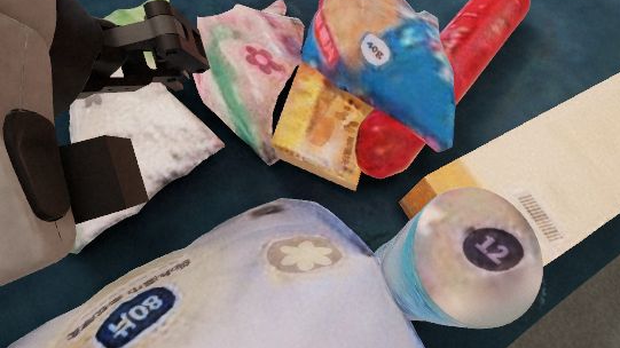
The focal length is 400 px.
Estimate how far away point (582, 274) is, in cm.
29.5
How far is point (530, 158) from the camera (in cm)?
25.1
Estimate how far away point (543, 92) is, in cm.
35.9
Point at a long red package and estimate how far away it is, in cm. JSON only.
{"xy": [481, 32], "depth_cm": 31.7}
